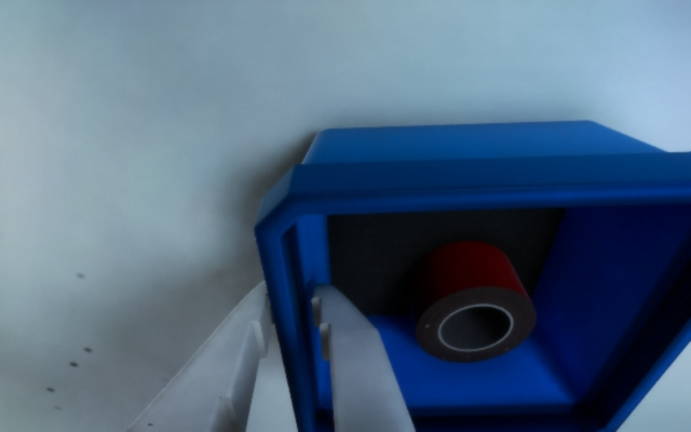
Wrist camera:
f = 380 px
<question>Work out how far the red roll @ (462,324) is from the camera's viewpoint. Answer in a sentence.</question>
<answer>As far as I can tell, the red roll @ (462,324) is 6.2 inches from the camera.</answer>
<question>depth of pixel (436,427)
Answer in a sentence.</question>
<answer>Pixel (436,427) lies at roughly 5.5 inches from the camera.</answer>
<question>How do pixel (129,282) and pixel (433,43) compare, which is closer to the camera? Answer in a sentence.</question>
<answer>Weighing pixel (129,282) against pixel (433,43) for camera distance, the nearer is pixel (433,43).</answer>
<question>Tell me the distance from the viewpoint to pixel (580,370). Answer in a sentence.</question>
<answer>Pixel (580,370) has a depth from the camera of 5.6 inches.</answer>
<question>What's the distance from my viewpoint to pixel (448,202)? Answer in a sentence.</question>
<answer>Looking through the camera, pixel (448,202) is about 3.0 inches away.</answer>
